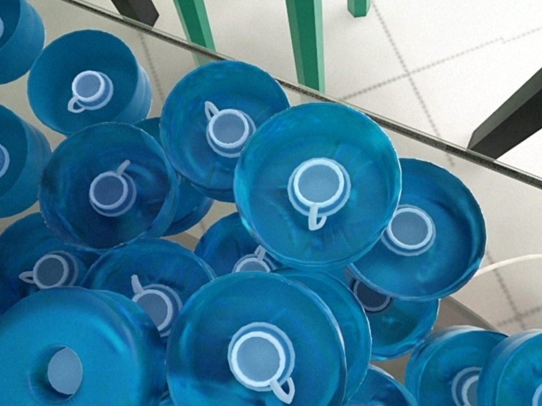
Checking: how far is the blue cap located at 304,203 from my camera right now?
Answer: around 0.150 meters
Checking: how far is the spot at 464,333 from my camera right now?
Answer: around 0.180 meters
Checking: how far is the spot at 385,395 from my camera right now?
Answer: around 0.198 meters
